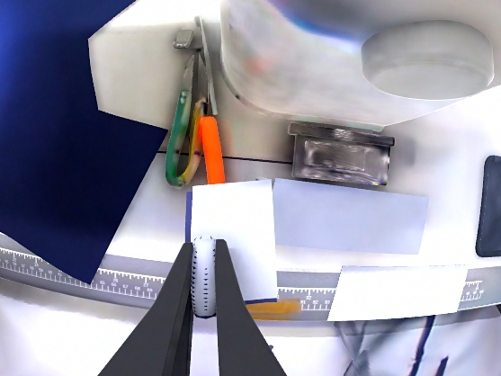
### Please estimate the fingertips' distance from the white strip @ (397, 285). Answer in centimetres. Number only.
19.6

### How much further along its pointing direction must the tool tip go to reach the level of the pale strip @ (343, 228) in centimetres? Number only.
7.1

### Measure the sideways offset of the pale strip @ (343, 228) from the jaws. Answer in centimetres.
right: 9.6

### From the fingertips, how far forward (along the gripper axis) is the transparent rectangular block @ (325, 151) in centimetres? Number only.
10.3

